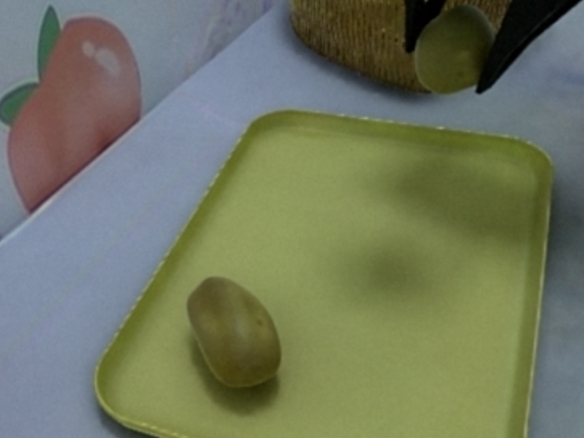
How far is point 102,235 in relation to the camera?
17.86 inches

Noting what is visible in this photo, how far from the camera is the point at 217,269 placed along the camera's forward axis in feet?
1.39

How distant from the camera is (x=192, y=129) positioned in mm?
551

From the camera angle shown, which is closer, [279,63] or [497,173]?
[497,173]

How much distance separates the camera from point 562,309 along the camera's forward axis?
0.40 m

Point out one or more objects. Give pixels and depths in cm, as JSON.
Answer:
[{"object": "yellow tray", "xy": [332, 231], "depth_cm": 45.2}]

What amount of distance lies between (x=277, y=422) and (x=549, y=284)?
0.620ft

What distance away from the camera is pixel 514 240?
44.4cm

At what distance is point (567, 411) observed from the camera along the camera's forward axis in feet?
1.16

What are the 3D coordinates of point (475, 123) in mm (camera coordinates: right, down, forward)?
(138, -71, 549)

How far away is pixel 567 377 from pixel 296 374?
14.1 cm

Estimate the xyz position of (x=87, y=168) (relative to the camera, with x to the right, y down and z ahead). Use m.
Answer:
(-0.161, -0.039, 0.513)

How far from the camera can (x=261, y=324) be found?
13.26 inches

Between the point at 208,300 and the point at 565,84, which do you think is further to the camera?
the point at 565,84

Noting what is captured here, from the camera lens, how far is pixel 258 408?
0.35 m

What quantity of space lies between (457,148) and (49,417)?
34.3cm

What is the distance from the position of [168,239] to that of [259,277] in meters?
0.07

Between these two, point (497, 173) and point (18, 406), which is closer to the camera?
point (18, 406)
